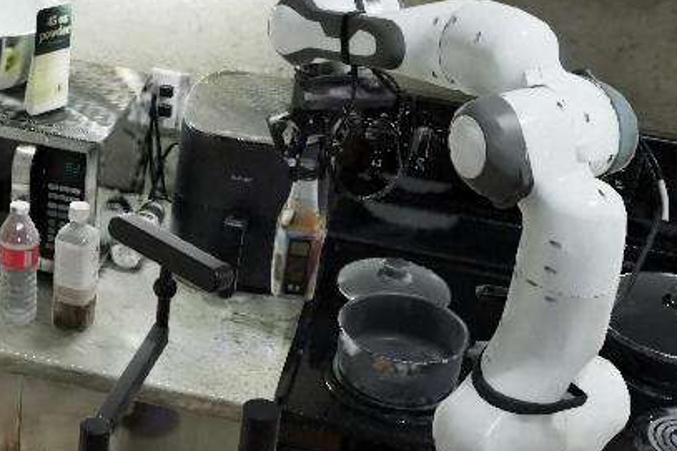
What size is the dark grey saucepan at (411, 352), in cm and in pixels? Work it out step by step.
Physical size ≈ 19.4 cm
Endpoints: (339, 316), (457, 375)
Size in the image = √((457 − 339)² + (375 − 316)²) = 132 px
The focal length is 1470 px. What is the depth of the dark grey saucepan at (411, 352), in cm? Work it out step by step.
Depth = focal length × physical size / size in the image = 1470 × 19.4 / 132 = 216.0 cm
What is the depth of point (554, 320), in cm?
155.6
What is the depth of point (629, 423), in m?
2.169
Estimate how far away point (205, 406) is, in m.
2.228
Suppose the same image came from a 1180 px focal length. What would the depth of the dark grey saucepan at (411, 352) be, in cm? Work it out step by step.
Depth = focal length × physical size / size in the image = 1180 × 19.4 / 132 = 173.4 cm
